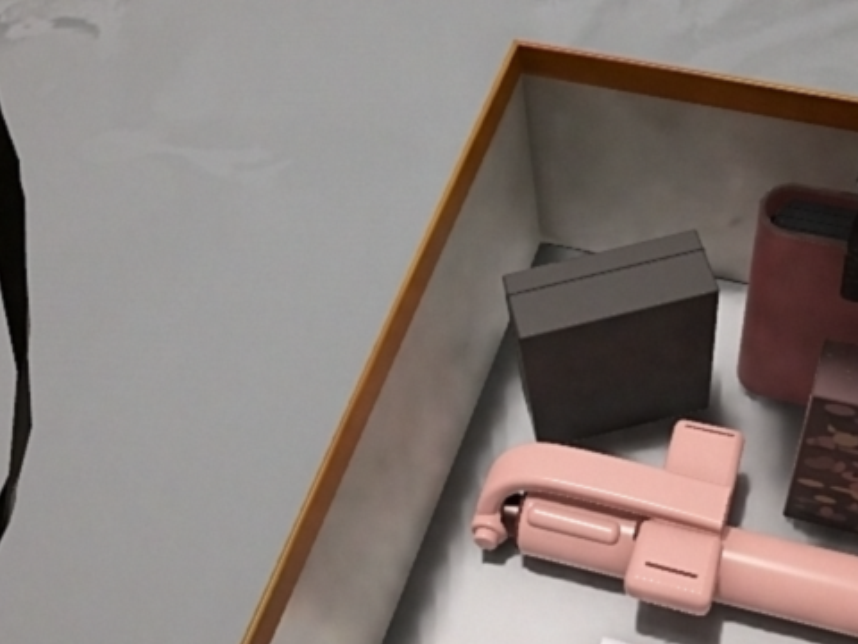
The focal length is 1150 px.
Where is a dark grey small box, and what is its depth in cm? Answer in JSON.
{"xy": [599, 364], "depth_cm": 40.9}
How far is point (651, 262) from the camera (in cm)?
39.5
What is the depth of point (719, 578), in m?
0.396
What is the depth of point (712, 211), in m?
0.452
